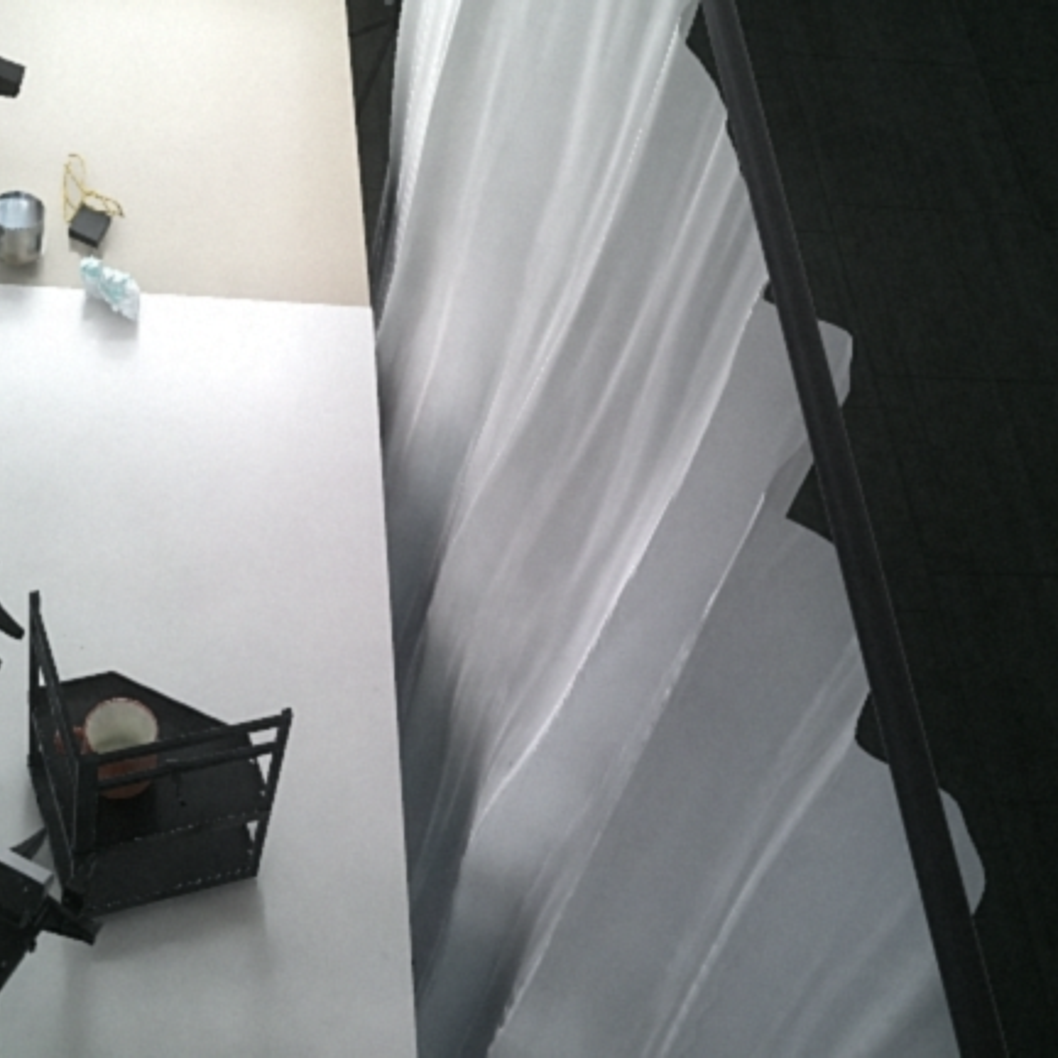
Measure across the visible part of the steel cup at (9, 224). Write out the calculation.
True size ≈ 10.7 cm
Edges: (9, 191), (9, 263)
Size in pixels = 263 - 191 = 72 px
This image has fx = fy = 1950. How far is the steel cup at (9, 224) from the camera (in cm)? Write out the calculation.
Depth = focal length · true size / size in pixels = 1950 · 10.7 / 72 = 289.8 cm
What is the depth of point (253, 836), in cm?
240.9
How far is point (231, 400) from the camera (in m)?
2.805
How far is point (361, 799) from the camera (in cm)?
246.2
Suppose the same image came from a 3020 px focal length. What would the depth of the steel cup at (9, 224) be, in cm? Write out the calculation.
Depth = focal length · true size / size in pixels = 3020 · 10.7 / 72 = 448.8 cm
